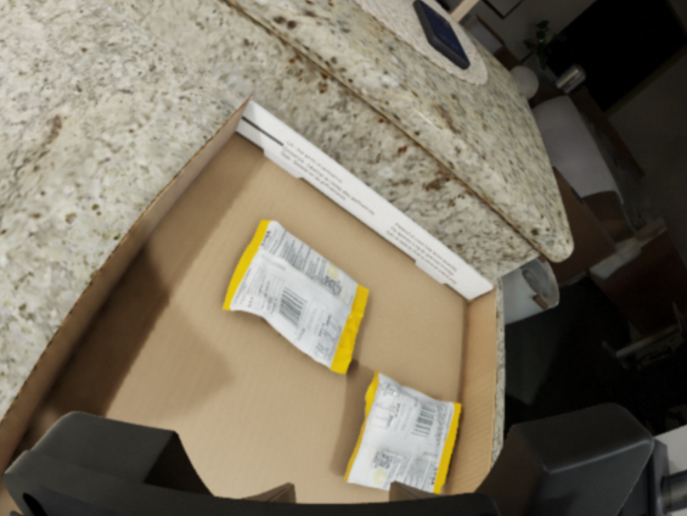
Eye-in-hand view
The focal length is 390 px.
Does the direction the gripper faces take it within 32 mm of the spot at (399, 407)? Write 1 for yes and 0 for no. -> 0
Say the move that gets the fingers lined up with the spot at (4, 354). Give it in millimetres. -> 190 mm to the left, then 22 mm up
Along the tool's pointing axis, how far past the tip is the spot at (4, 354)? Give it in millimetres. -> about 34 mm
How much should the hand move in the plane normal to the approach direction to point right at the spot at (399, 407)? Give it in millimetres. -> 45 mm to the right, then 64 mm down
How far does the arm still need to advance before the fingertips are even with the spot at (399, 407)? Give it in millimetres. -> about 136 mm
